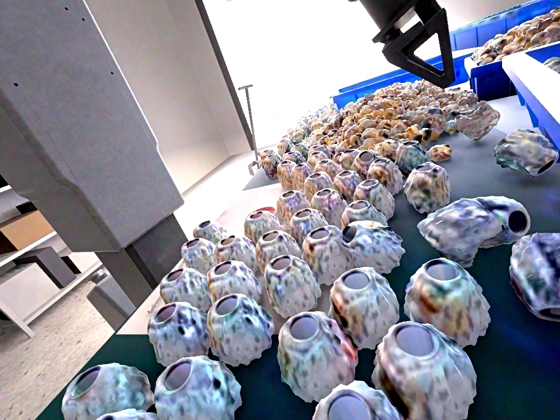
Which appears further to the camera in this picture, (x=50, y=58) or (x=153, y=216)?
(x=153, y=216)

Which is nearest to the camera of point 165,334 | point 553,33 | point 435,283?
point 435,283

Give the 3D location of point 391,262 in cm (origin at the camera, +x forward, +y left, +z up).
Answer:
(18.5, -7.8, -3.7)

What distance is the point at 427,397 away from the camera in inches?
4.04

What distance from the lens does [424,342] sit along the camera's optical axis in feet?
0.40

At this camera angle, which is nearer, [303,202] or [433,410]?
[433,410]

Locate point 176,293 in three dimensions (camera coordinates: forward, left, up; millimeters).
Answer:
(212, 83, -67)

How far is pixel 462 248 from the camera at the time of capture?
16.6cm

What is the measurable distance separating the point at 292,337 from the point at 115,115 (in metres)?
0.46

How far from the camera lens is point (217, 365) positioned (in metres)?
0.14

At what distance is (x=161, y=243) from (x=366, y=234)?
431 mm

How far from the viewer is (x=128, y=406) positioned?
0.15 m

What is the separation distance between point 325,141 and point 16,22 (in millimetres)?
468

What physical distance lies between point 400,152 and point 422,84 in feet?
0.96

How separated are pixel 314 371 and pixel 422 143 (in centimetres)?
35.4

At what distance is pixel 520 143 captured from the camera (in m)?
0.24

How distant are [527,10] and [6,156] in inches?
39.74

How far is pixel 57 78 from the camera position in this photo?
36.4cm

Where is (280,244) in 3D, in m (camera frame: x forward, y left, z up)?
(0.218, 0.000, -0.029)

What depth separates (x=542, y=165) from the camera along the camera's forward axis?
0.23 m

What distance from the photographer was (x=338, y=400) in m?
0.10

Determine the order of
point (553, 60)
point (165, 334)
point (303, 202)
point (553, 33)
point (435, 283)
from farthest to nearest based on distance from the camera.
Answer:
point (553, 33) > point (553, 60) > point (303, 202) > point (165, 334) > point (435, 283)

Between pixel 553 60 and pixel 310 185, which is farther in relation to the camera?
pixel 553 60
